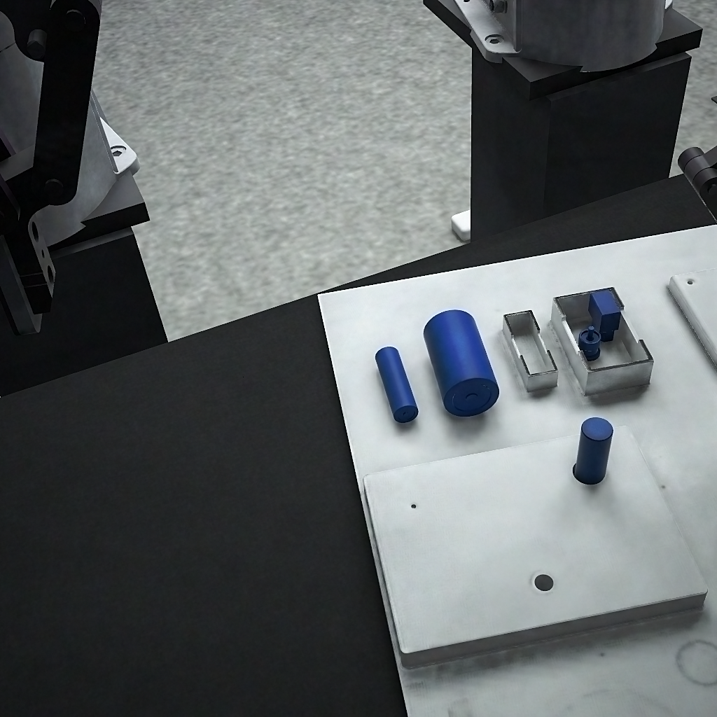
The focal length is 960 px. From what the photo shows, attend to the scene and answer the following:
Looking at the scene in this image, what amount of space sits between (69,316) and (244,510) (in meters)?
0.29

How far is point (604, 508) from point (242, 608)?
194 mm

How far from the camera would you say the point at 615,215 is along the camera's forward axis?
687 millimetres

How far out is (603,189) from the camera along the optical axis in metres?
0.90

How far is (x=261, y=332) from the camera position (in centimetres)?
63.2

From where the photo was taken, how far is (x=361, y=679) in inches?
18.16

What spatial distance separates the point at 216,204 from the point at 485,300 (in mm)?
1470

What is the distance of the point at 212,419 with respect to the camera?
0.58 meters

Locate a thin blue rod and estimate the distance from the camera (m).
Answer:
(399, 382), 0.563 m

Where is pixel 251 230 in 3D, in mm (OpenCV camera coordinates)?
(-219, -260, 1946)

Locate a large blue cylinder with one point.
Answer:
[468, 377]

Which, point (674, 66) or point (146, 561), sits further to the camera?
point (674, 66)

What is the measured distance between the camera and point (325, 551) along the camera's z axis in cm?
51.2

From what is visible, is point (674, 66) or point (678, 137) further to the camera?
point (678, 137)

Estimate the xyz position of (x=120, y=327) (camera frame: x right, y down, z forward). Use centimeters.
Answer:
(-19.2, -2.5, 77.2)

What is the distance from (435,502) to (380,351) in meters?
0.12

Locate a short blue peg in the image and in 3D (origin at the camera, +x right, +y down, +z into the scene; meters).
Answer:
[592, 463], at (0.121, 0.054, 0.493)

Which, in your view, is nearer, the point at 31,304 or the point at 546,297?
the point at 31,304

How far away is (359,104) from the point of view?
224.0cm

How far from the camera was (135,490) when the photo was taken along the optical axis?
55.0 cm
